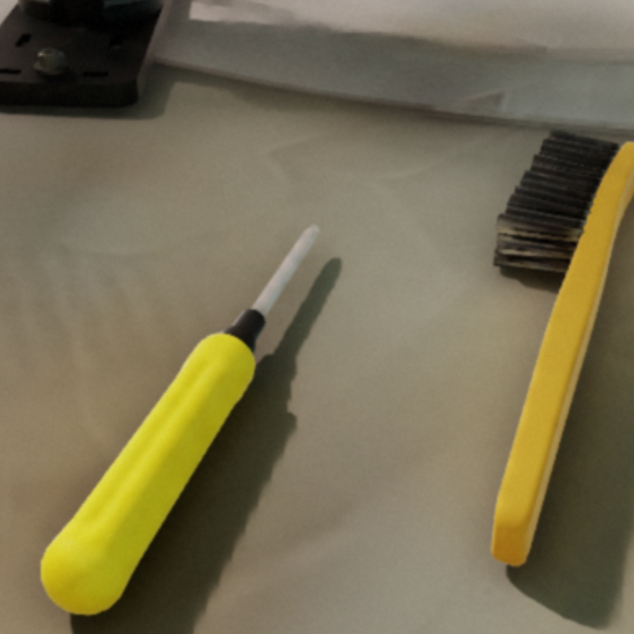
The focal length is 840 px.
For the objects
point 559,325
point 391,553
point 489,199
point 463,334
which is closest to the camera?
point 391,553

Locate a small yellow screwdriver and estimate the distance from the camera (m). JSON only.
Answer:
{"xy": [82, 550], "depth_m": 0.139}

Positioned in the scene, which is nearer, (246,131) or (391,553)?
(391,553)

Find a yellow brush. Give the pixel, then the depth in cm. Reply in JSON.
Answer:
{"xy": [589, 176], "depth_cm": 25.2}

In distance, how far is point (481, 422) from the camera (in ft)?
0.63

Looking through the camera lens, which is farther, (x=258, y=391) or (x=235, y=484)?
(x=258, y=391)

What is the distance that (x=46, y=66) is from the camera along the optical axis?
322 millimetres

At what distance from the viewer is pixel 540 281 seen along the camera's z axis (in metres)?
0.24

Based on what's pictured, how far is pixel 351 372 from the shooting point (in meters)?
0.20

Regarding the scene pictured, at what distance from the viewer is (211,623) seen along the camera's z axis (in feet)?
0.48

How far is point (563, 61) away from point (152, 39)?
186 mm

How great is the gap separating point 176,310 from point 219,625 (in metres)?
0.10

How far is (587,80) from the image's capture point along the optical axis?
353mm

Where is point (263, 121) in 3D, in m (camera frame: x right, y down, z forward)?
(-0.022, -0.079, 0.331)

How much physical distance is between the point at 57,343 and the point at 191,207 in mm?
79

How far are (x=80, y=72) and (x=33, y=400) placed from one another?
185 millimetres

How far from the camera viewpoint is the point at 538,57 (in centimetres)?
38.1

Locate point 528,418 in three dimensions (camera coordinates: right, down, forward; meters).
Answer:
(0.041, 0.020, 0.167)

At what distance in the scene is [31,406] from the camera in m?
0.19
